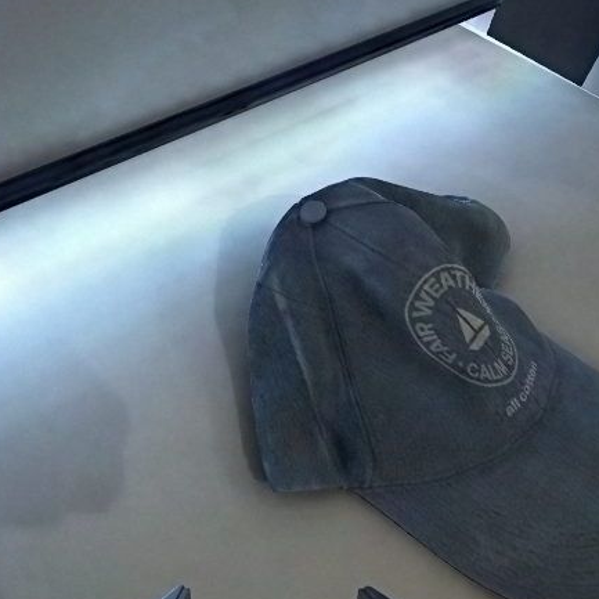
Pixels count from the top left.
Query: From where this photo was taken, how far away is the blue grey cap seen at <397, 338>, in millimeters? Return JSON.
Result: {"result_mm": 266}
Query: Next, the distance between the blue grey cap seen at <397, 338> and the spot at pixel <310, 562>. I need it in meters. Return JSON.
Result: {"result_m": 0.113}
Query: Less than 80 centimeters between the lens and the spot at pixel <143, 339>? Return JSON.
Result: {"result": true}
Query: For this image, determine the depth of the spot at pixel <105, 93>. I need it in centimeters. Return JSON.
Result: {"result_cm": 32.5}
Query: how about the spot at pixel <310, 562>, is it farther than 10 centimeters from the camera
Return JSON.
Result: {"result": true}
